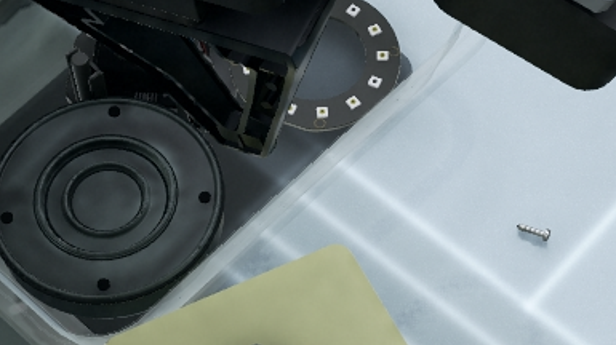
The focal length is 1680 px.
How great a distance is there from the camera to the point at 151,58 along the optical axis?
0.378 meters

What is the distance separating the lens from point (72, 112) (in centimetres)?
53.4

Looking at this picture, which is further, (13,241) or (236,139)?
(13,241)

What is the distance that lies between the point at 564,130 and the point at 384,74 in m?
0.062

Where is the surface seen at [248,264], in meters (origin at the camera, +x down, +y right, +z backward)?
(0.029, -0.019, -0.532)

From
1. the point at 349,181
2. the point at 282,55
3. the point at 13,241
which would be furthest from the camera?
the point at 349,181

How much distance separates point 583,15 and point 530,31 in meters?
0.013

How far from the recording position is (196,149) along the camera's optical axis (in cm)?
52.6

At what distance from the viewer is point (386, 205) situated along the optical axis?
1.778 ft

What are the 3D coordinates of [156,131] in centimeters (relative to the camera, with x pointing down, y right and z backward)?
(-1.3, -4.8, -53.0)

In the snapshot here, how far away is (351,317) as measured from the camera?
458 mm

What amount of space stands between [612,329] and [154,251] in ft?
0.468

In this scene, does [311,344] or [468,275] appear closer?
[311,344]

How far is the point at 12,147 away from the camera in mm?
526

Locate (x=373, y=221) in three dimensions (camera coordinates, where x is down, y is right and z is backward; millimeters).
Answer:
(16, 21, -539)

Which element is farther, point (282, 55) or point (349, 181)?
point (349, 181)

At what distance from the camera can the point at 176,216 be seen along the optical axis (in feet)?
1.687

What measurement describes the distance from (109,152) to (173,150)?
0.067 ft

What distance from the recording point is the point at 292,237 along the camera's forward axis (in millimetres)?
537

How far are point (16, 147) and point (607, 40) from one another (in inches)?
10.30

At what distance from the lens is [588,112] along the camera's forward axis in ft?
1.831

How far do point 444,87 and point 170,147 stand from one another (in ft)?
0.324

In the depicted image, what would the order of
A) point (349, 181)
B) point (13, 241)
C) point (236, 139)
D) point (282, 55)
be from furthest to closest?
point (349, 181) → point (13, 241) → point (236, 139) → point (282, 55)
